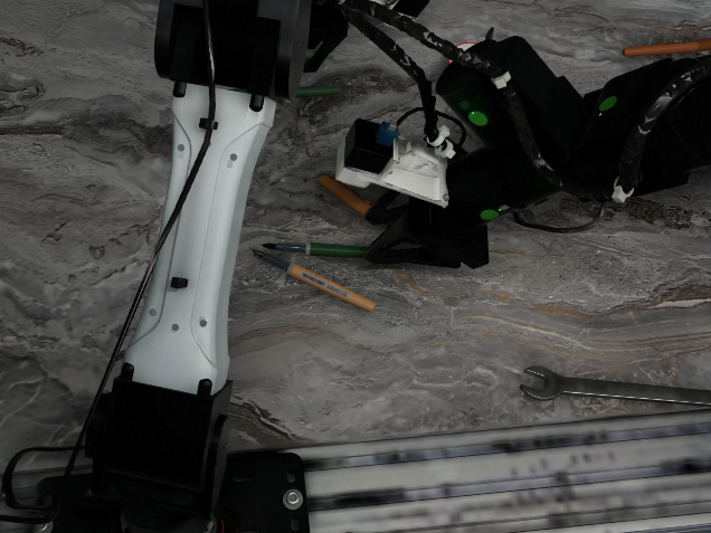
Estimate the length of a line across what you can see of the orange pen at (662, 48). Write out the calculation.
Physical size ≈ 8.2 cm
Opposite edges: (622, 52), (698, 45)
Size in pixels = sqrt((698 - 622)^2 + (52 - 45)^2) = 76 px
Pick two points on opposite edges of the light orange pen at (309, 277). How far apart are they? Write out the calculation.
Physical size ≈ 12.1 cm
Opposite edges: (252, 251), (375, 308)
Size in pixels = sqrt((375 - 252)^2 + (308 - 251)^2) = 136 px
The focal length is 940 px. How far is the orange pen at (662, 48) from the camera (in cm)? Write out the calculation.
Depth = focal length * physical size / size in pixels = 940 * 8.2 / 76 = 101.4 cm
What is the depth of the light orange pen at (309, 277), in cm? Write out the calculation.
Depth = focal length * physical size / size in pixels = 940 * 12.1 / 136 = 83.6 cm
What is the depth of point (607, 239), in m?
0.861
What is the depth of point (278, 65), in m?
0.600
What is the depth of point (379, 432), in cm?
74.6
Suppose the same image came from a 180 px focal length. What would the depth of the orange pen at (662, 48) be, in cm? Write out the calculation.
Depth = focal length * physical size / size in pixels = 180 * 8.2 / 76 = 19.4 cm
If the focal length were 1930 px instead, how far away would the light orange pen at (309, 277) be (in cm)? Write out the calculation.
Depth = focal length * physical size / size in pixels = 1930 * 12.1 / 136 = 171.7 cm
